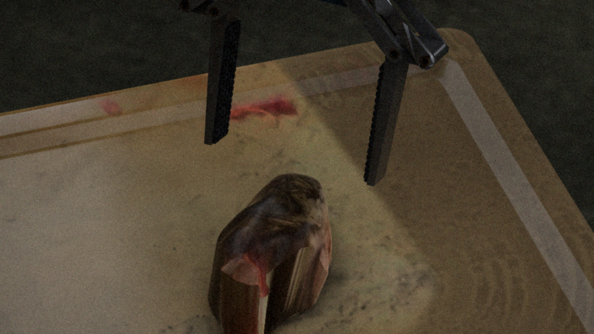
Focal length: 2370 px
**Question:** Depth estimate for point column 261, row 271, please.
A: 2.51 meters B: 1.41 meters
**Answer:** B

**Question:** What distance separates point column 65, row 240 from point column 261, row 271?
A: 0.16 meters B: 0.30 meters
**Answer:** A

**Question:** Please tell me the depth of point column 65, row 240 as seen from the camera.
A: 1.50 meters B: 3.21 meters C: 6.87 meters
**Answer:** A

